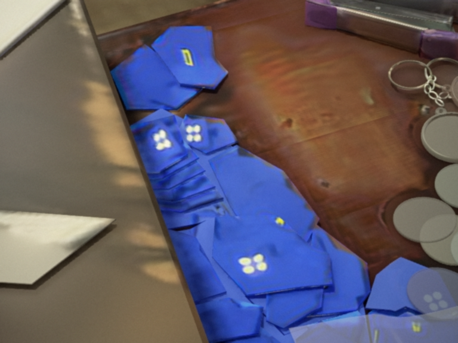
<question>How long is the blue fabric tag at pixel <293, 301> in reality? Report lengths in cm. Answer in JSON.</question>
<answer>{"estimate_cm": 3.1}</answer>
<question>How far away from the viewer does the translucent disc at pixel <421, 222> sit? Report lengths in cm. Answer in JSON.</question>
<answer>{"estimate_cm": 49.9}</answer>
<question>Say the depth of the blue fabric tag at pixel <293, 301>. Report lengths in cm. Answer in JSON.</question>
<answer>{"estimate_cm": 46.5}</answer>
